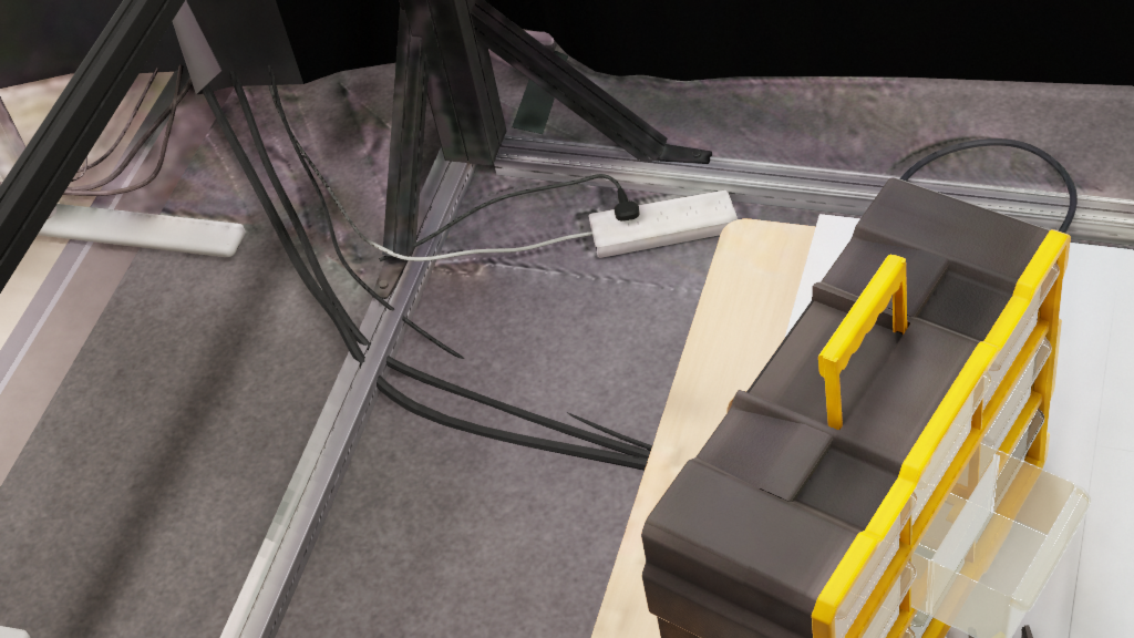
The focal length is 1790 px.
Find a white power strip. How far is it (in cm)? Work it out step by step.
Pixel: (606, 227)
Edges: (590, 227), (730, 200)
Size in pixels = √((730 - 590)² + (227 - 200)²) = 143 px
Actual size ≈ 21.8 cm
Distance from the camera = focal length × actual size / size in pixels = 1790 × 21.8 / 143 = 272.9 cm
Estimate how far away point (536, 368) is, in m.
2.602
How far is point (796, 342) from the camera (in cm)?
136.4
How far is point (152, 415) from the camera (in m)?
2.645
